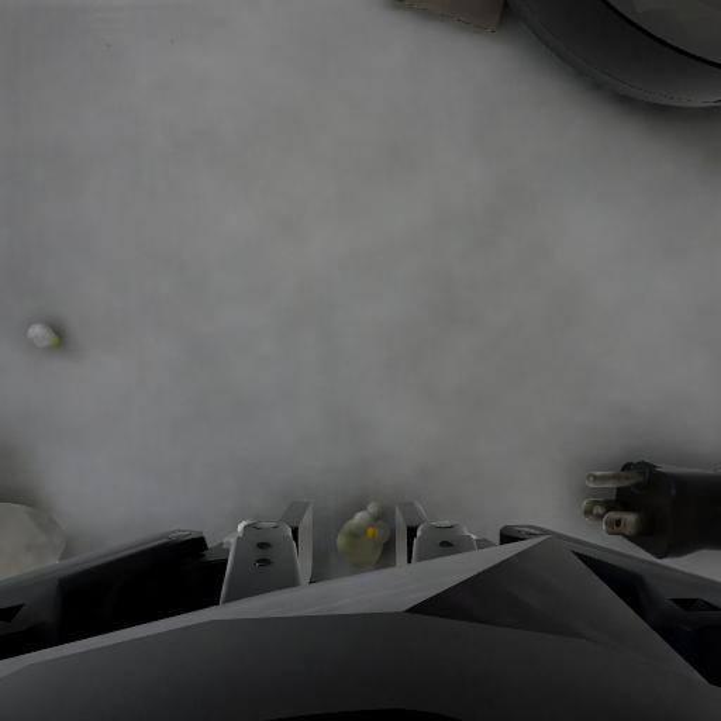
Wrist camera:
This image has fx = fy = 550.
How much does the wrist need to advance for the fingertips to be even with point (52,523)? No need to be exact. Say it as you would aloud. One centimetre.
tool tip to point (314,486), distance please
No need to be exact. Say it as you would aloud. Two centimetres.
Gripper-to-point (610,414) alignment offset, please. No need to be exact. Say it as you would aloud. Nine centimetres to the right, four centimetres up.
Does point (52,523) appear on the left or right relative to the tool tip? Left.
